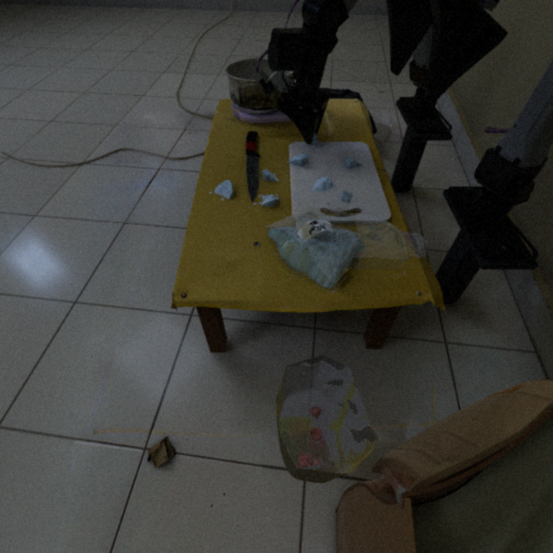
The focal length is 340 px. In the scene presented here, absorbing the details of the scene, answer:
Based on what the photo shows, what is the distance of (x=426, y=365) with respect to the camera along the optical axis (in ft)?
2.450

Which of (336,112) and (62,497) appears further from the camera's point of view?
(336,112)

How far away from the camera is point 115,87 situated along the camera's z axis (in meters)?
1.717

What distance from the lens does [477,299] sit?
862mm

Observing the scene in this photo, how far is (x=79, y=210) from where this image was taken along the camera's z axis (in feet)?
3.591

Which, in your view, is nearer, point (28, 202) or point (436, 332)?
point (436, 332)

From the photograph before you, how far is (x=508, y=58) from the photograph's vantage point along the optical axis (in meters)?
1.025

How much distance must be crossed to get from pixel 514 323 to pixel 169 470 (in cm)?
82.7

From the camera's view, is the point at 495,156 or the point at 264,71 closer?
the point at 495,156

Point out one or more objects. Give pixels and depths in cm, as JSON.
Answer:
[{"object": "lilac kitchen scale", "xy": [269, 115], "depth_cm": 95.3}, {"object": "crumpled brown scrap", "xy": [163, 447], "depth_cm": 62.7}, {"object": "white cutting board", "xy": [306, 177], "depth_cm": 78.7}, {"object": "translucent container", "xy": [317, 390], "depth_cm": 70.7}, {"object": "knife", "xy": [251, 162], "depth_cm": 83.1}]

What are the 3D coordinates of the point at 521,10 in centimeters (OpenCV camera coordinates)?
(70.7, -76.7, 98.0)

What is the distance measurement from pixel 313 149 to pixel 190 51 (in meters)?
1.702

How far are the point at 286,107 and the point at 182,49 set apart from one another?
5.709 ft

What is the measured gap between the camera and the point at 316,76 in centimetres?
74.5

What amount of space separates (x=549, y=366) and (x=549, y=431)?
46.7 cm

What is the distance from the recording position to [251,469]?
618mm

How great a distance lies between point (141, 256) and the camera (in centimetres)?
96.3

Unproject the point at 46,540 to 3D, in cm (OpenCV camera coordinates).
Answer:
(-37.6, 43.1, 55.4)
